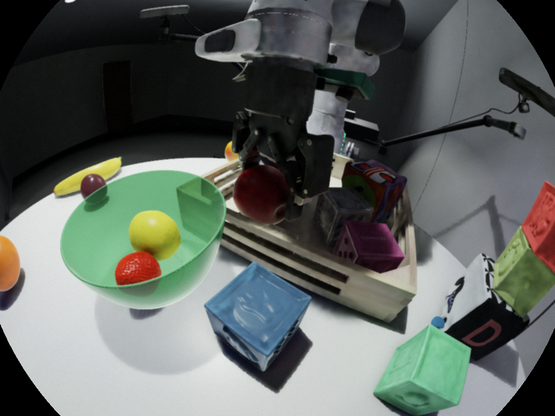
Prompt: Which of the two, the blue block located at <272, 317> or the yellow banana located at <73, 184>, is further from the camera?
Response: The yellow banana.

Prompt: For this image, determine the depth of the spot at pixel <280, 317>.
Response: ~0.12m.

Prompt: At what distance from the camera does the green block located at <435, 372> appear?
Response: ~0.08m.

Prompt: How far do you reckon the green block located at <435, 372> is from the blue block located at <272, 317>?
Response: ~0.13m.

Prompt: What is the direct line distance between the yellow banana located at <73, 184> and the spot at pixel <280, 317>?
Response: ~0.44m.

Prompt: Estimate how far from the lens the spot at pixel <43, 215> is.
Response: ~0.21m.

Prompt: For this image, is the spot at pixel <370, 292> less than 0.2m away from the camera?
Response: Yep.

